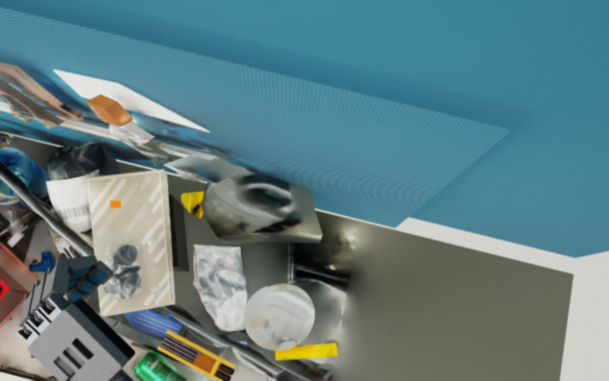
What's the range from the camera to the beige striped box at 130,209? 105.7 centimeters
How far off is the grey jerrycan at 270,202 from the crumpled plastic bag at 220,280? 23.1 centimeters
Distance of the beige striped box at 130,209 relative to the black block at 178,212? 12.3 centimeters
Give me the range from the camera to the crumpled plastic bag at 220,280. 117.2 centimeters
how far away is the grey jerrycan at 270,202 from the camera in this shot 105.6 centimeters
Tell me how far into the scene the point at 177,236 sits, measured from the camera. 110.5 centimeters
From where this photo was taken, how far away is the black block at 178,212? 115.9 centimeters
